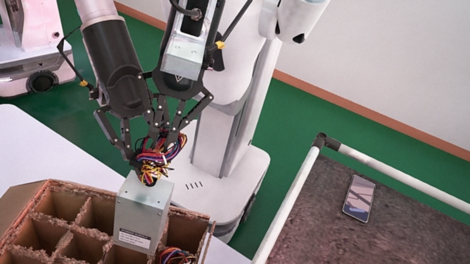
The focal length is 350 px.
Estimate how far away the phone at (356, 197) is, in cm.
105.0
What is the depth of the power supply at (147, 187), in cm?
59.0
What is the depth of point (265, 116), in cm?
249.0
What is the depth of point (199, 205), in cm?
150.8
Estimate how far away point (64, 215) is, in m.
0.883
